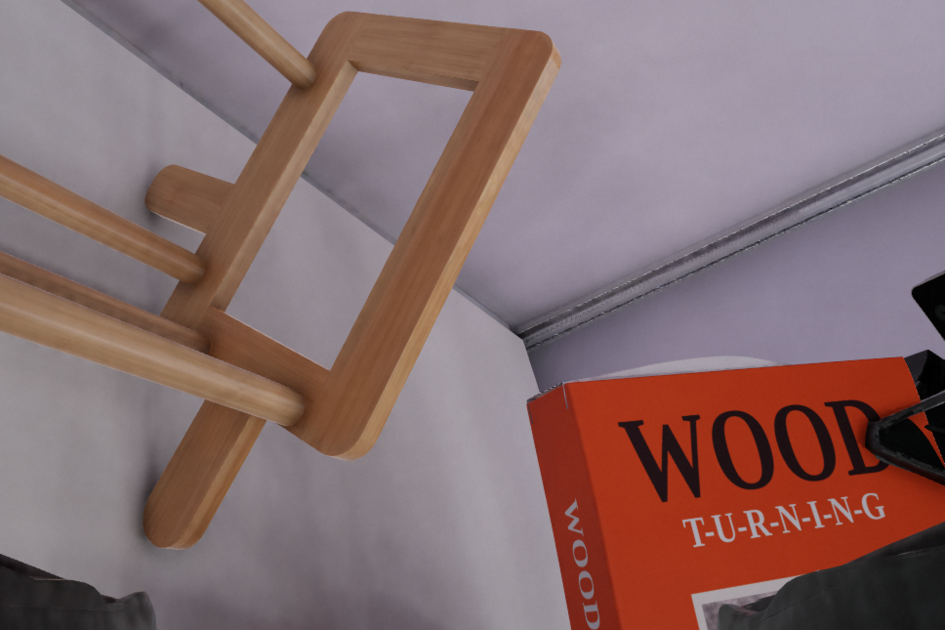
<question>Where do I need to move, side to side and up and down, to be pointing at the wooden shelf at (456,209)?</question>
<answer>right: 0.3 inches, then up: 1.0 inches</answer>
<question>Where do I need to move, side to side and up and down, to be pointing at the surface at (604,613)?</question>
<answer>right: 2.4 inches, then down: 4.8 inches</answer>
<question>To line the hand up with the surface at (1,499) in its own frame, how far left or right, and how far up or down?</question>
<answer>left: 6.4 inches, then down: 3.1 inches</answer>
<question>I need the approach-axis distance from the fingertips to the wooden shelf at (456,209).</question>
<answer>8.8 inches</answer>
